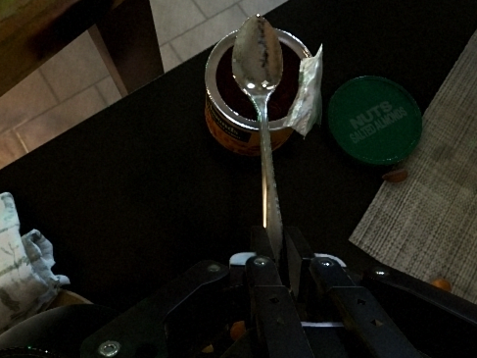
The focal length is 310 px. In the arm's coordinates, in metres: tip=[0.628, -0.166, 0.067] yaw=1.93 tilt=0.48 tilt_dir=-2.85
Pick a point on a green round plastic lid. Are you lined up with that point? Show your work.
Green round plastic lid: pixel (363, 126)
Where the gripper would land: (246, 246)
Offset right in the image ≈ 0.106 m
Offset up in the image ≈ 0.111 m
Image right, in the arm's axes = (cos(yaw), sin(yaw)) = (cos(1.93), sin(1.93)) = (-0.352, 0.936)
Image up, in the arm's axes = (-sin(yaw), cos(yaw)) = (-0.936, -0.352)
Move = offset right × image right + offset up × image up = 0.106 × (-0.352, 0.936) + 0.111 × (-0.936, -0.352) = (-0.141, 0.060) m
New position = tip + move = (0.628, -0.166) + (-0.141, 0.060) = (0.487, -0.106) m
Distance to move = √((-0.141)² + 0.060²) = 0.153 m
Lined up (within 0.02 m)? 0.153 ≥ 0.02, so no
